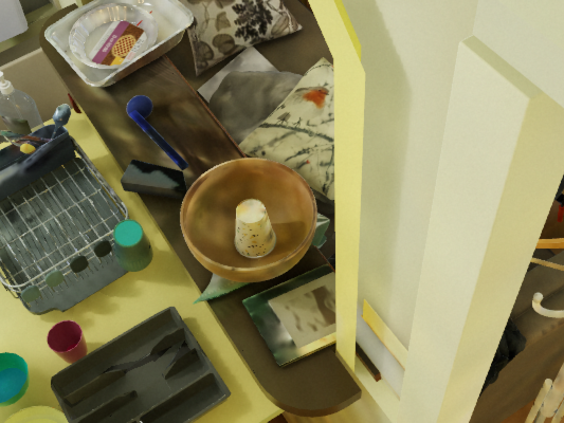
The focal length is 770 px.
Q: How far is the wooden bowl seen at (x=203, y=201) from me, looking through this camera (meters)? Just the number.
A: 1.62
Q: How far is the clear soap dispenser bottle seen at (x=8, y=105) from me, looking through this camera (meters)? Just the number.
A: 1.90
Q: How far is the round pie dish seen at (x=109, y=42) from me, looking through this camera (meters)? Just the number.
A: 2.01
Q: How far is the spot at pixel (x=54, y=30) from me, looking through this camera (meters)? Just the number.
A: 2.00
